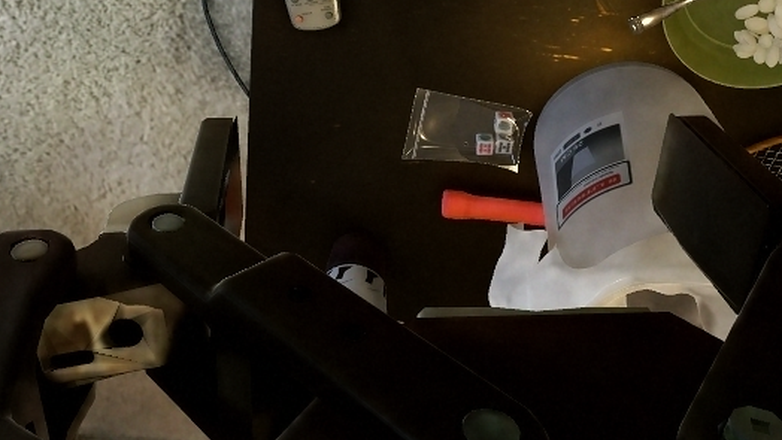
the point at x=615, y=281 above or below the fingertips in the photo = below
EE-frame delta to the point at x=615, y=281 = 150 mm to the right, 197 mm down, 214 mm forward
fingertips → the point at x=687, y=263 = 335 mm
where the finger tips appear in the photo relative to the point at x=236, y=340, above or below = above
